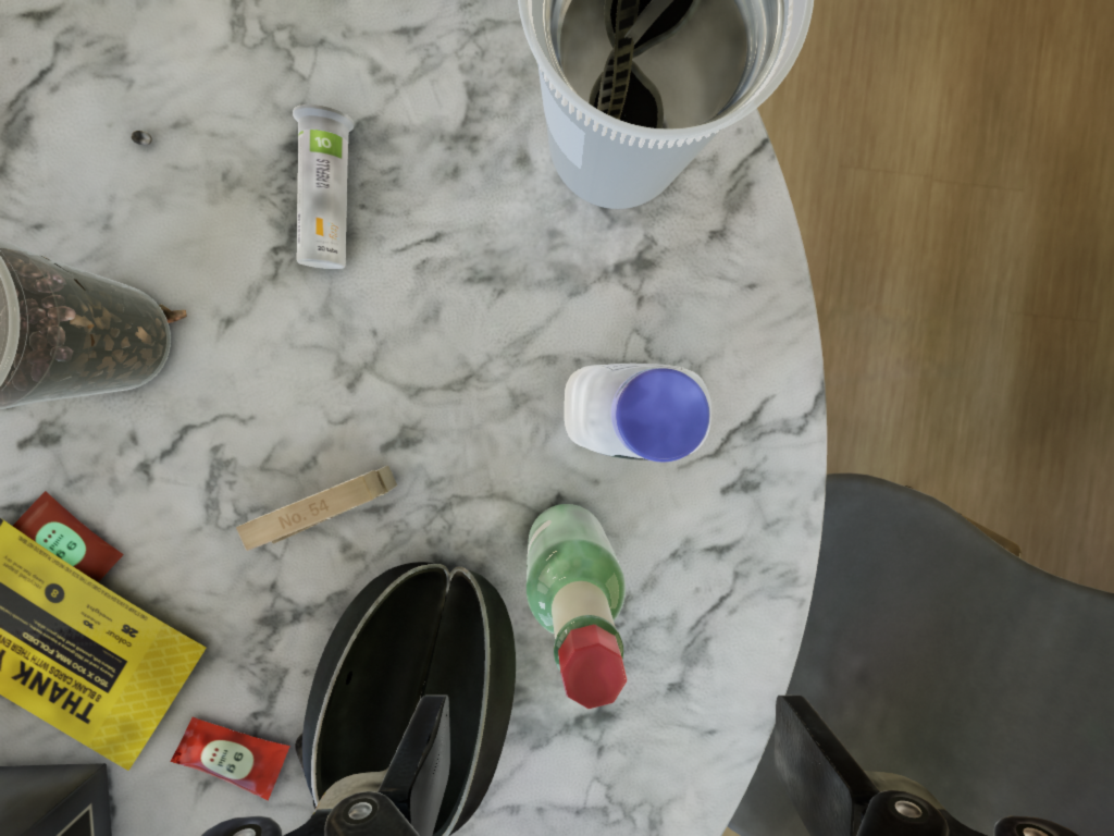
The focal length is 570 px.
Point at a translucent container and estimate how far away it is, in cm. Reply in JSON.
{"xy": [635, 159], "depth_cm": 26.4}
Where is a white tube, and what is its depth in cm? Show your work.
Pixel: (313, 120)
Endpoints: (323, 105), (323, 267)
Size in the image = 267 - 105 = 162 px
True size ≈ 8.9 cm
Depth = focal length · true size / size in the image = 570 · 8.9 / 162 = 31.3 cm
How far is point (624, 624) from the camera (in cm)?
37.3
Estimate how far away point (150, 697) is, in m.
0.36
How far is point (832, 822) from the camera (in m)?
0.12
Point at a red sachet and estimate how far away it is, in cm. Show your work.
Pixel: (86, 558)
Endpoints: (29, 508), (107, 572)
Size in the image = √((107 - 29)² + (572 - 508)²) = 101 px
True size ≈ 6.2 cm
Depth = focal length · true size / size in the image = 570 · 6.2 / 101 = 35.0 cm
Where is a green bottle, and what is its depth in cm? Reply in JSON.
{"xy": [583, 593], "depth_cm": 23.6}
